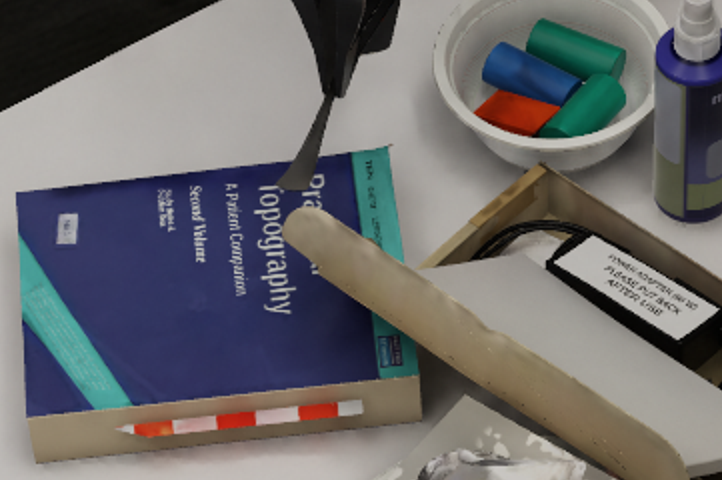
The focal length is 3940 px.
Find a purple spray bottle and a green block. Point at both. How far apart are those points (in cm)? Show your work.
Purple spray bottle: at (703, 105), depth ≈ 241.8 cm
Green block: at (571, 43), depth ≈ 255.9 cm
Offset in the image plane ≈ 8.1 cm
Depth offset = 255.9 − 241.8 = 14.1 cm
Distance = √(offset in the image plane² + depth offset²) = √(8.1² + 14.1²) = 16.3 cm
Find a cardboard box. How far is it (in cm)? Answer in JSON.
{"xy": [449, 319], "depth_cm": 228.1}
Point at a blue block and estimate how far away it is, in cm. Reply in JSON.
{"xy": [501, 69], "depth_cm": 255.8}
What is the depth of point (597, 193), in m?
2.535
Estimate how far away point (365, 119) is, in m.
2.594
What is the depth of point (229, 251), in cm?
247.6
